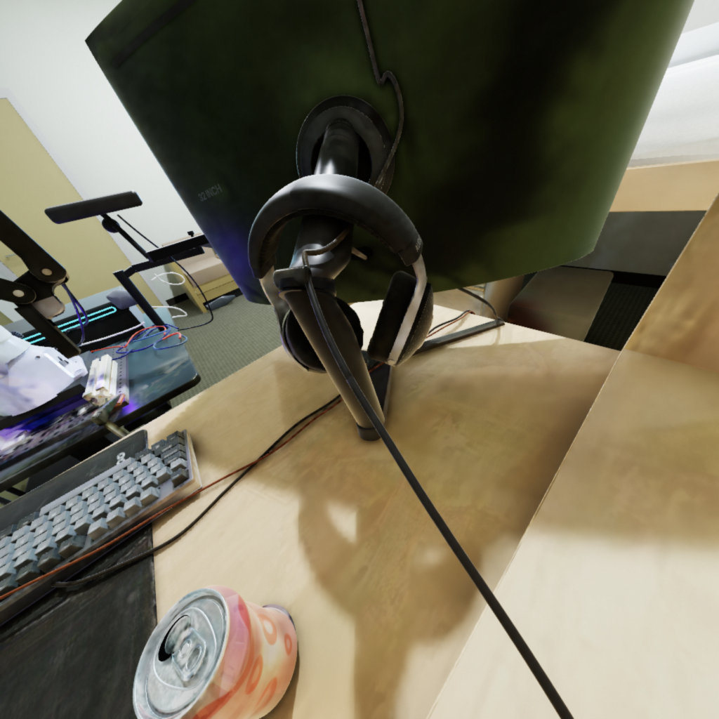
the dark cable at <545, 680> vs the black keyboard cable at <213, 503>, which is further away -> The black keyboard cable.
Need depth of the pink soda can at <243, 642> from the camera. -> Roughly 156 mm.
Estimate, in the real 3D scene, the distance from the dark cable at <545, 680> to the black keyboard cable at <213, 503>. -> Roughly 374 mm.
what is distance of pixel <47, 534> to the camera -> Roughly 316 mm.
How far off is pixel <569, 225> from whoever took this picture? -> Roughly 357 mm.
